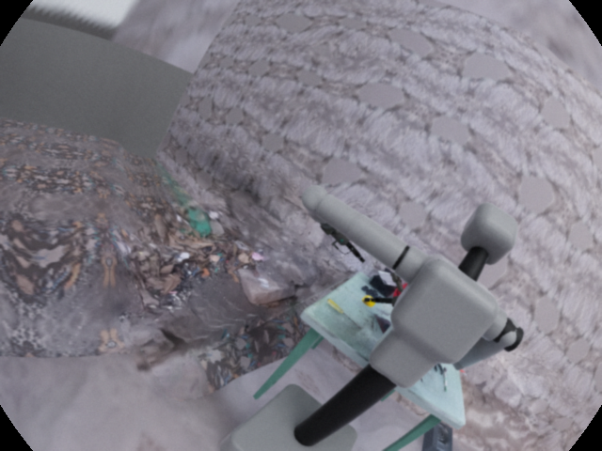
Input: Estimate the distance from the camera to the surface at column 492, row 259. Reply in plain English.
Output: I'd say 52.6 cm.
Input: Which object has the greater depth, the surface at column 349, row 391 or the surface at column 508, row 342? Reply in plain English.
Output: That's the surface at column 349, row 391.
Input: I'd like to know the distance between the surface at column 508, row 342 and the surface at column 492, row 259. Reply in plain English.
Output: About 24.9 cm, straight-line.
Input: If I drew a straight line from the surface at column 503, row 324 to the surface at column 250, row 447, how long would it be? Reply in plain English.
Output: Roughly 97.7 cm.
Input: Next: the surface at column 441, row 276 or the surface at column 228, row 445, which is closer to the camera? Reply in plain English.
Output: The nearer one is the surface at column 441, row 276.
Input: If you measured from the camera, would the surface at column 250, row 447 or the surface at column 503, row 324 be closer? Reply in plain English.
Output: Closer: the surface at column 503, row 324
